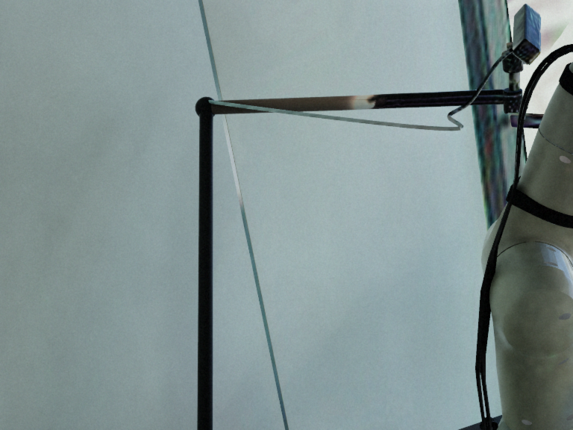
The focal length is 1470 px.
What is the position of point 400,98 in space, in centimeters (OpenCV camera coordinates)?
(18.0, -18.3, 232.9)

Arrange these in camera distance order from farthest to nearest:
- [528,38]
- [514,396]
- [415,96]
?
[415,96], [528,38], [514,396]

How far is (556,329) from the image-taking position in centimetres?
171.5

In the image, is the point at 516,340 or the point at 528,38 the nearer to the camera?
the point at 516,340

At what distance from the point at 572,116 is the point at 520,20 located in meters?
0.59

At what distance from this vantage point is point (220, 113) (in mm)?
2449

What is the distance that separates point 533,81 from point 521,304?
0.26 metres

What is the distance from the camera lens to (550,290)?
171.5 cm

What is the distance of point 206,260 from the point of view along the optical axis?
2299mm

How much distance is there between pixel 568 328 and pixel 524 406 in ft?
0.57

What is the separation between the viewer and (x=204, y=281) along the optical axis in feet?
7.48

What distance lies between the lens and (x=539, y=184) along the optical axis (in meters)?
1.74

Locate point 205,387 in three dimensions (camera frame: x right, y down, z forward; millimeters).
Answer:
(-120, 255, 2188)

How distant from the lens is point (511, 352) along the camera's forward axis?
1790mm

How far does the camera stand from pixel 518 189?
70.05 inches

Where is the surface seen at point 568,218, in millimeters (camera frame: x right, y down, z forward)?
(332, 4, 1737)

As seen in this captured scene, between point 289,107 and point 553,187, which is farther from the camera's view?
point 289,107

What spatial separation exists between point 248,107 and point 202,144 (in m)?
0.10

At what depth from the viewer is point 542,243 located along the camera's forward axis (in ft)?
5.93

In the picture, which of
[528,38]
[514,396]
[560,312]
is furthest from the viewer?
[528,38]

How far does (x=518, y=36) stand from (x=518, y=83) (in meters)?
0.09

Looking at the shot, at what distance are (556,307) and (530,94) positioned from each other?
0.819 ft

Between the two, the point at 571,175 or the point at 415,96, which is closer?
the point at 571,175
